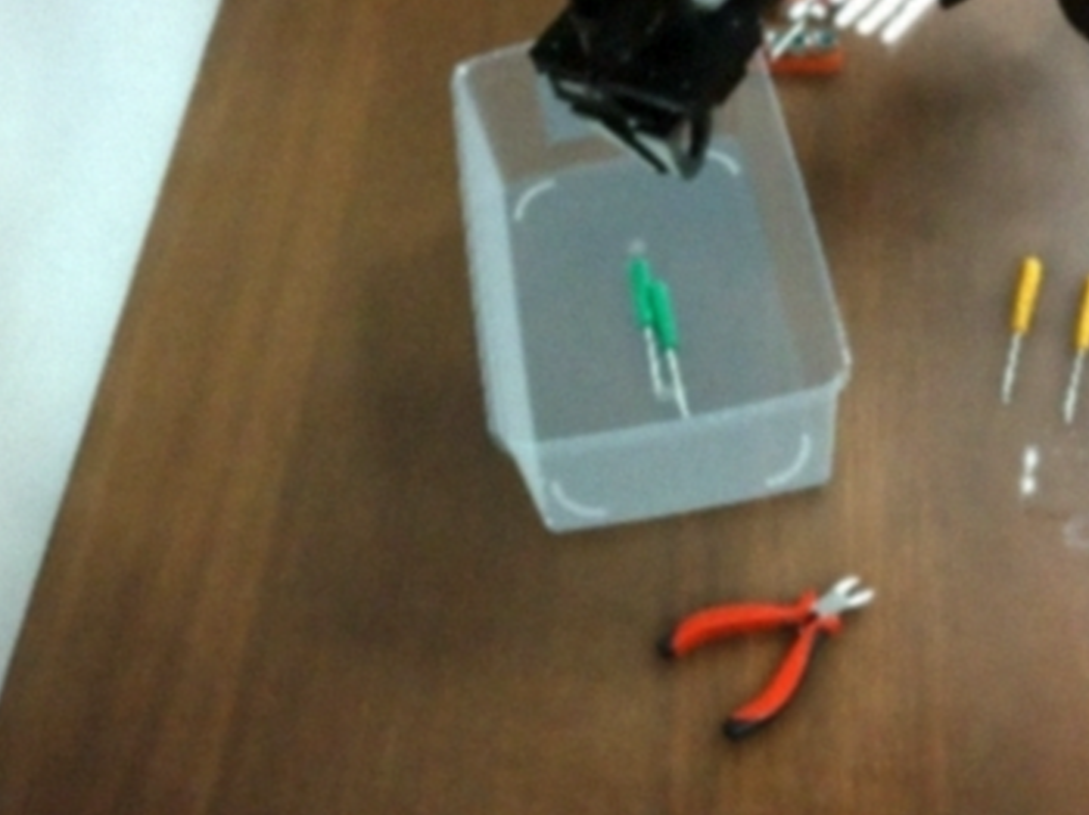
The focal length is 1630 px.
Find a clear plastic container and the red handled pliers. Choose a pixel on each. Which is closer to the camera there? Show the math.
Clear plastic container: pixel (524, 166), depth ~ 108.0 cm
Red handled pliers: pixel (829, 605), depth ~ 83.5 cm
Depths: 83.5 < 108.0
Closer: red handled pliers
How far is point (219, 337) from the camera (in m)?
1.072
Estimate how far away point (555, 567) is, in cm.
90.1
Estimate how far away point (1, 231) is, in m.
0.960
